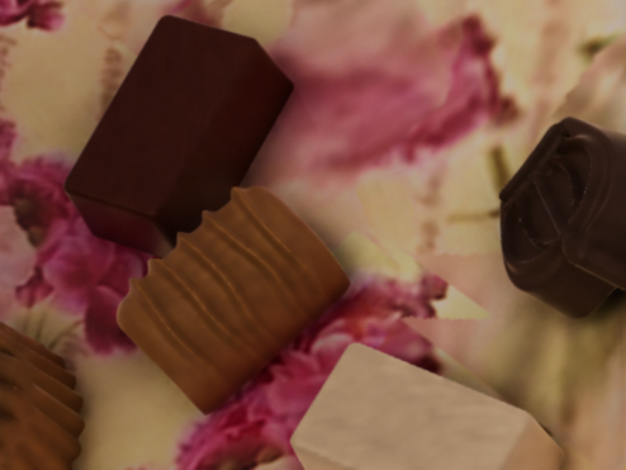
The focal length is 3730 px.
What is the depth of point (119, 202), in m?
0.582
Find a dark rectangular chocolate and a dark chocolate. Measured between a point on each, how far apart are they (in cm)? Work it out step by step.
Dark rectangular chocolate: pixel (145, 195), depth ≈ 58.1 cm
Dark chocolate: pixel (587, 191), depth ≈ 54.4 cm
Offset across the image ≈ 6.8 cm
Depth offset = 58.1 − 54.4 = 3.7 cm
Total distance = √(offset across the image² + depth offset²) = √(6.8² + 3.7²) = 7.7 cm
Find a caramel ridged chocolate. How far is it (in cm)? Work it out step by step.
Location: (268, 262)
Edges: (153, 362), (306, 223)
Size in the image = √((306 − 153)² + (362 − 223)²) = 207 px
Physical size ≈ 3.1 cm
Depth = focal length × physical size / size in the image = 3730 × 3.1 / 207 = 55.9 cm
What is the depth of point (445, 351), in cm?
56.5
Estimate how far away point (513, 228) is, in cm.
55.8
